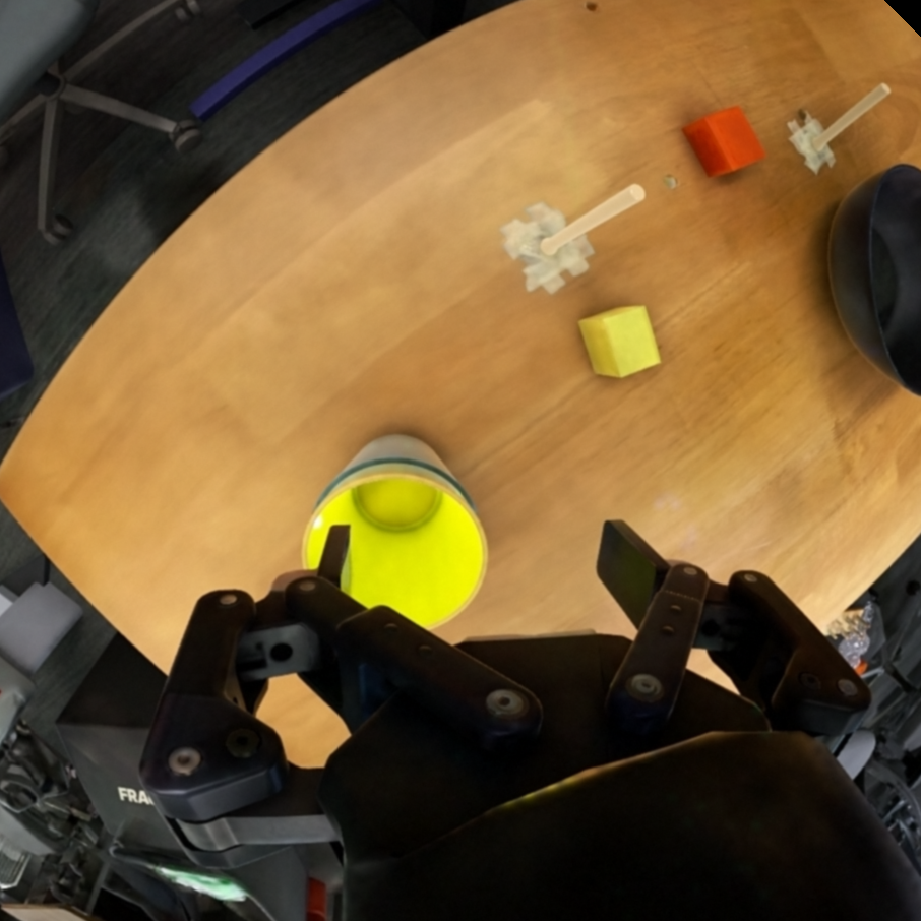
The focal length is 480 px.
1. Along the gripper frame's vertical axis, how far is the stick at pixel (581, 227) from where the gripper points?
The up/down move of the end effector in its own frame that lines it up with the stick at pixel (581, 227) is 0.122 m up.
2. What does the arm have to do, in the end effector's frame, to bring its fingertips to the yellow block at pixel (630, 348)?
It's 0.101 m right, 0.065 m up and 0.091 m forward.
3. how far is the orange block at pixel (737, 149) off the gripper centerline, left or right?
That's 0.173 m right.
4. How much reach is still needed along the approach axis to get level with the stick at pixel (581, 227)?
The stick at pixel (581, 227) is 0.068 m ahead.
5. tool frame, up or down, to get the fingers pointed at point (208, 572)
In the tool frame, pointing straight at point (208, 572) requires the gripper to move down.
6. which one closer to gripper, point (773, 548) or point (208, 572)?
Point (208, 572) — that one's closer.
